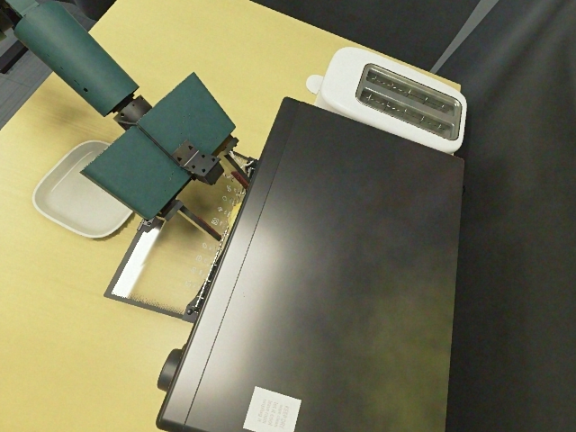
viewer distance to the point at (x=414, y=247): 29.2 cm
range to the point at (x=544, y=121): 48.2 cm
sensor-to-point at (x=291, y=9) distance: 87.7 cm
